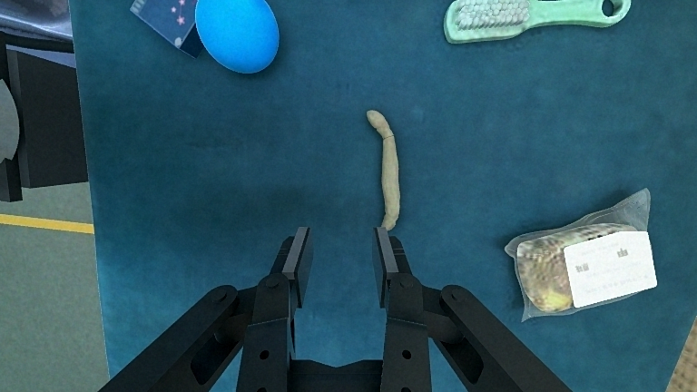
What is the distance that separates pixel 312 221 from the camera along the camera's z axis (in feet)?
0.855

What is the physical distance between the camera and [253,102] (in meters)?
0.238

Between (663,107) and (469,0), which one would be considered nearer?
(469,0)

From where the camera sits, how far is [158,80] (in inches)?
9.25

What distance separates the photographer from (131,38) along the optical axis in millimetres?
228

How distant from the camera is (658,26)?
0.222 meters

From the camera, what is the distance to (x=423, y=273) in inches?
10.66

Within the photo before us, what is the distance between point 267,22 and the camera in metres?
0.183

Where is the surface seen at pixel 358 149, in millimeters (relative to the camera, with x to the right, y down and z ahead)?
(10, -49, 246)

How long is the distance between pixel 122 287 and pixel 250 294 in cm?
30.0

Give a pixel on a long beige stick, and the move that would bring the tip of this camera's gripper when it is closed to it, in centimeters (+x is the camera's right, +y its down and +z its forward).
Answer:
[389, 154], offset (4.5, -6.9, 10.2)

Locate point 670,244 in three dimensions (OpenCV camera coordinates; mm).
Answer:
(358, 54, 261)

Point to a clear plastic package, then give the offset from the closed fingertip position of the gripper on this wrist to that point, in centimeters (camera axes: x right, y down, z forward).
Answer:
[578, 274], offset (22.8, 4.8, 9.8)

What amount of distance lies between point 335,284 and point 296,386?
218 millimetres

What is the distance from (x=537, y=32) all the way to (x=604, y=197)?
0.186 metres

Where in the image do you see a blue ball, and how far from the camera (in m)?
(230,29), 0.171 m

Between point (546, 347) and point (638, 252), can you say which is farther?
point (546, 347)

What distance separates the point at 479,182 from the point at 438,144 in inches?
2.40

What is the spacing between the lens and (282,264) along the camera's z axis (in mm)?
109

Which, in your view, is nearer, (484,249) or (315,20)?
(315,20)
